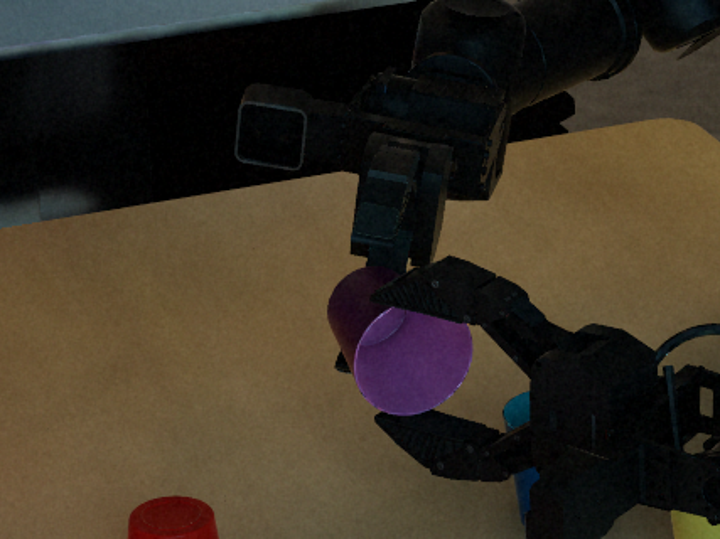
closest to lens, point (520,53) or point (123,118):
point (520,53)
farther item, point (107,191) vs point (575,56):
point (107,191)
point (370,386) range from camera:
1.92 meters
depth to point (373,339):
1.98 meters
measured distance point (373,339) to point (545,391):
0.19 meters
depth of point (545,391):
1.81 meters
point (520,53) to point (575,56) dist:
0.09 meters
